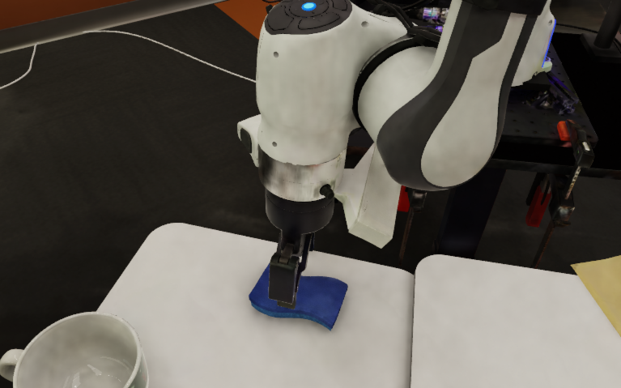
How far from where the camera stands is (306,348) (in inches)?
25.42

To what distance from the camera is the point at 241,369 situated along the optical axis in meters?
0.622

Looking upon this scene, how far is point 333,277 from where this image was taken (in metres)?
0.727

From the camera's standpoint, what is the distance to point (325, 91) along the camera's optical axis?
0.432 m

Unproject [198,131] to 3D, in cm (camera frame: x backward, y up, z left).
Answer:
(-198.1, 23.3, 41.8)

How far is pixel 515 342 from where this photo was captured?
0.651m

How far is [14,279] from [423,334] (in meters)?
1.252

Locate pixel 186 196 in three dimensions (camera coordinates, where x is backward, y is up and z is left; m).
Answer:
(-1.727, -0.008, 0.404)

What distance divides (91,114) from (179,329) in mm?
1602

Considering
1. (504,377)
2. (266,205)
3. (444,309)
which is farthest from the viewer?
(444,309)

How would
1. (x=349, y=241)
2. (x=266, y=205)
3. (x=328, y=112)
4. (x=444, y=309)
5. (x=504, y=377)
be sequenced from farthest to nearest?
(x=349, y=241) → (x=444, y=309) → (x=504, y=377) → (x=266, y=205) → (x=328, y=112)

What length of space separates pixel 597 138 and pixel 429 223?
0.934 m

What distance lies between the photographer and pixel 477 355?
635 mm

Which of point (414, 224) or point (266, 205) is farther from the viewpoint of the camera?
point (414, 224)

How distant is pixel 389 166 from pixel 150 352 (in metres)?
0.389

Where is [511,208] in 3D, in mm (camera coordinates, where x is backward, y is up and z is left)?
(-1749, -48, -662)

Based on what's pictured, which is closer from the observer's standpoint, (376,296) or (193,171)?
(376,296)

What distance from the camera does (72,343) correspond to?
22.97 inches

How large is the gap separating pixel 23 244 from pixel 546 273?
4.682 ft

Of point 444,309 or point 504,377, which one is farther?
point 444,309

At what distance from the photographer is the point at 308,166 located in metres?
0.482

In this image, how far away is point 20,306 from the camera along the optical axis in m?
1.399

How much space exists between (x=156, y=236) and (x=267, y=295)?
20.4 cm
